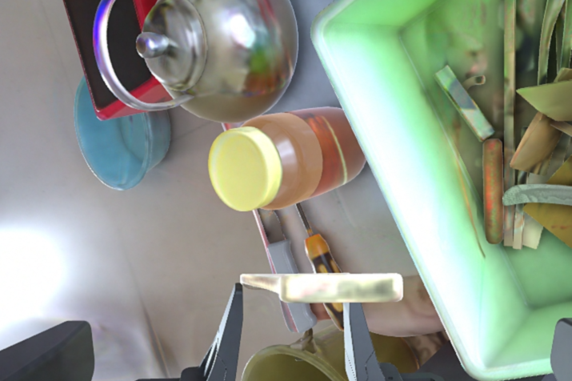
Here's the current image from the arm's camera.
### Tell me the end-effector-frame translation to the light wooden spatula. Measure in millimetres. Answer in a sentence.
The gripper-frame move from the fingertips to the light wooden spatula is 10 mm to the right, 10 mm up and 6 mm forward.

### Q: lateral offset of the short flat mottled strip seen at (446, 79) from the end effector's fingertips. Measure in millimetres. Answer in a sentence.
The side-to-side move that centers the gripper on the short flat mottled strip seen at (446, 79) is 143 mm to the right.

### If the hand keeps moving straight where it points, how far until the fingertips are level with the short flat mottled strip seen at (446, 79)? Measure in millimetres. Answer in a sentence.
The remaining forward travel before the fingers are even with the short flat mottled strip seen at (446, 79) is 395 mm.

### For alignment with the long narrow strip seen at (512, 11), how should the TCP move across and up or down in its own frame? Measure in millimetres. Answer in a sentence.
The planar move that aligns the end effector with the long narrow strip seen at (512, 11) is 184 mm to the right and 82 mm up.

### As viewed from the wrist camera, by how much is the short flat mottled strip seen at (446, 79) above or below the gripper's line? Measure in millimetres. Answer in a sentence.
In the gripper frame, the vertical correction needed to align with the short flat mottled strip seen at (446, 79) is 30 mm up.

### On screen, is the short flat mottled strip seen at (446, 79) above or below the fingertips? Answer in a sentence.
In the picture, the short flat mottled strip seen at (446, 79) is above the fingertips.

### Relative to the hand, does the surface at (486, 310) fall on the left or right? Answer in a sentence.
To reach the surface at (486, 310), the hand has to go right.

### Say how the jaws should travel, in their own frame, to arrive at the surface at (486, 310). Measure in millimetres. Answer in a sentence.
Move 169 mm to the right, 147 mm down and 319 mm forward.

